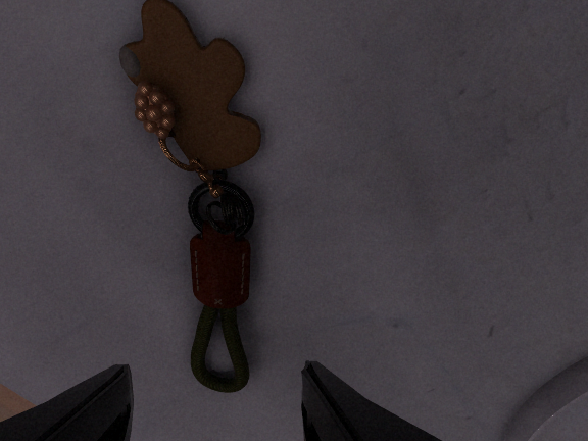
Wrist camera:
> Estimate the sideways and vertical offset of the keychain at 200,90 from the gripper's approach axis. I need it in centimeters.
It's 0.7 cm to the left and 8.0 cm up in the gripper's frame.
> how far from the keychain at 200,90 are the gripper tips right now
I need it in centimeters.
I estimate 9.4 cm.
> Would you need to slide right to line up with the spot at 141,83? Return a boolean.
False
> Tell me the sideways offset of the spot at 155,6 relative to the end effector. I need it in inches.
I'd say 0.8 in to the left.
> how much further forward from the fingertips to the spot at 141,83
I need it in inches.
The spot at 141,83 is 1.8 in ahead.
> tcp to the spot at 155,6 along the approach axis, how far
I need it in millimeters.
Looks like 43 mm.
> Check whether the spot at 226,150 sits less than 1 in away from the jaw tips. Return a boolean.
False
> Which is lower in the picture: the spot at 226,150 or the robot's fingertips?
In the picture, the robot's fingertips appear lower than the spot at 226,150.
